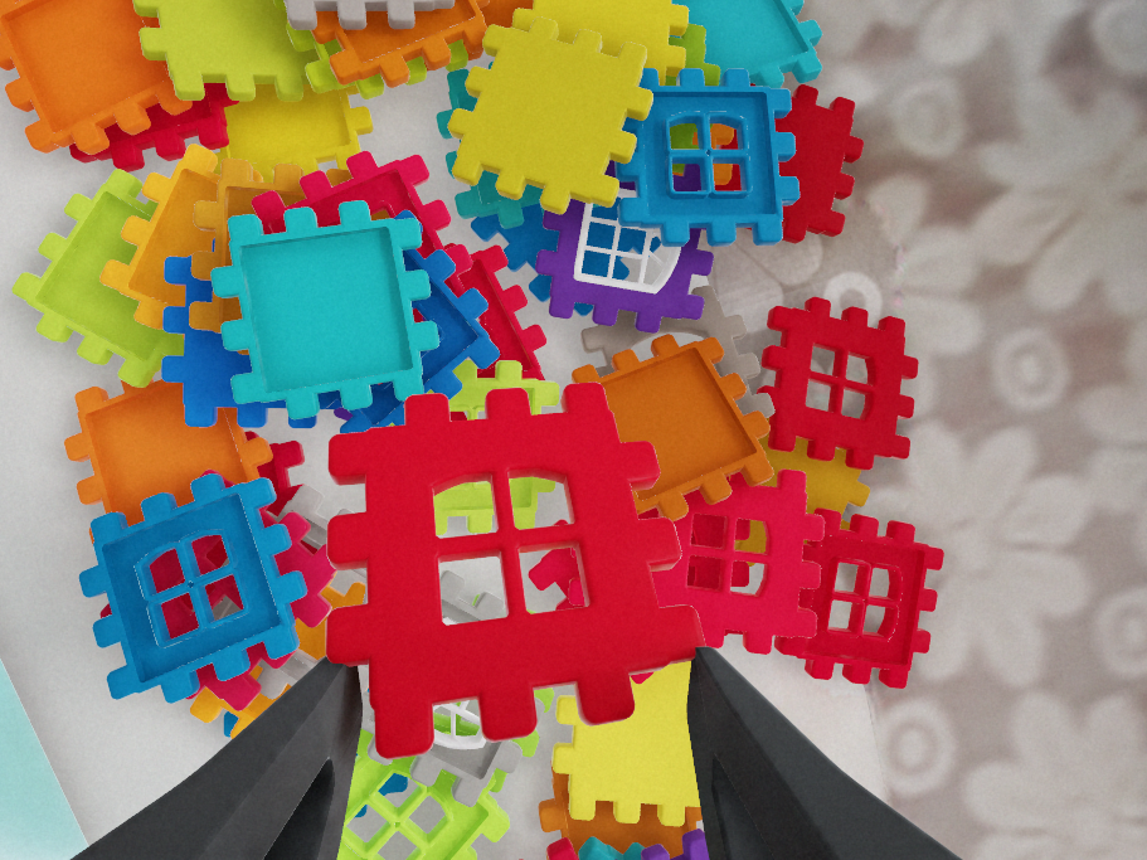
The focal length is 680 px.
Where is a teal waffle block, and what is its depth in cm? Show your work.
Pixel: (356, 278)
Edges: (221, 325), (430, 289)
Size in pixels = sqrt((430 - 221)**2 + (325 - 289)**2) = 212 px
Real size ~ 5.5 cm
Distance = focal length * real size / size in pixels = 680 * 5.5 / 212 = 17.6 cm
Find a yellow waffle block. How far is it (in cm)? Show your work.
Pixel: (568, 91)
Edges: (464, 85), (635, 141)
Size in pixels = sqrt((635 - 464)**2 + (141 - 85)**2) = 180 px
Real size ~ 5.5 cm
Distance = focal length * real size / size in pixels = 680 * 5.5 / 180 = 20.8 cm
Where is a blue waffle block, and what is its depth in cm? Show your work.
Pixel: (722, 208)
Edges: (706, 85), (706, 239)
Size in pixels = 239 - 85 = 154 px
Real size ~ 4.7 cm
Distance = focal length * real size / size in pixels = 680 * 4.7 / 154 = 20.8 cm
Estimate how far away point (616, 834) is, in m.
0.22
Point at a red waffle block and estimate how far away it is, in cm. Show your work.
Pixel: (620, 547)
Edges: (477, 419), (530, 734)
Size in pixels = sqrt((530 - 477)**2 + (734 - 419)**2) = 319 px
Real size ~ 4.9 cm
Distance = focal length * real size / size in pixels = 680 * 4.9 / 319 = 10.4 cm
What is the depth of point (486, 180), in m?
0.22
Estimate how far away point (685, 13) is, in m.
0.22
